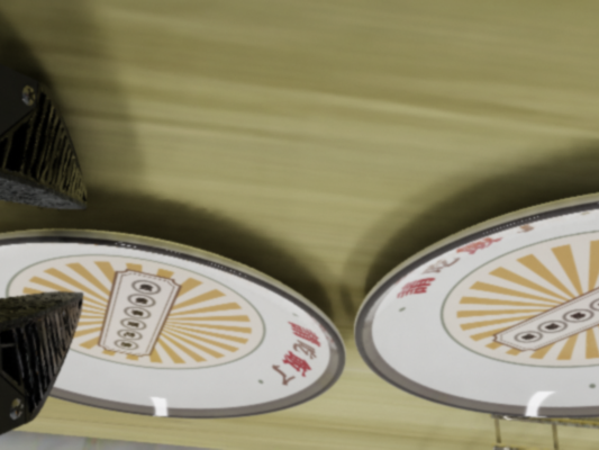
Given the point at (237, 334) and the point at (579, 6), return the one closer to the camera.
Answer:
point at (579, 6)
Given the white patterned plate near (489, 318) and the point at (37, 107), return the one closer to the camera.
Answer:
point at (37, 107)
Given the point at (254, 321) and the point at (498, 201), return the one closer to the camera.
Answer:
point at (498, 201)
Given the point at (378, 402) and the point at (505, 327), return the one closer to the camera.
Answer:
point at (505, 327)
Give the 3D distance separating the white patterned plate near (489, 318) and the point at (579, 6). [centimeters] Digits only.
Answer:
14.5
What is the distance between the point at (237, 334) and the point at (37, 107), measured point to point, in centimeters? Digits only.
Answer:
15.4
